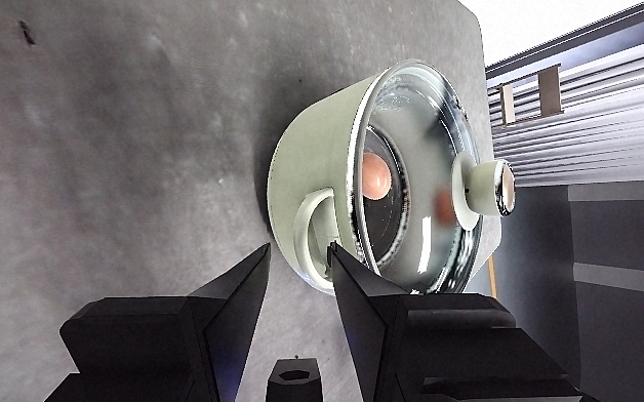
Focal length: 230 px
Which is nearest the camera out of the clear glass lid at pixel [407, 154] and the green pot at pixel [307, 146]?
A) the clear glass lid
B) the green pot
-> A
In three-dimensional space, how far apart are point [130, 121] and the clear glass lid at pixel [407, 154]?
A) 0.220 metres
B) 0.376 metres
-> A
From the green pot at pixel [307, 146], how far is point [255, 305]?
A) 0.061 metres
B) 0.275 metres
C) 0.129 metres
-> C
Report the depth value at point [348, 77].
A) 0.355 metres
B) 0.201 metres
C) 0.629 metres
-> A
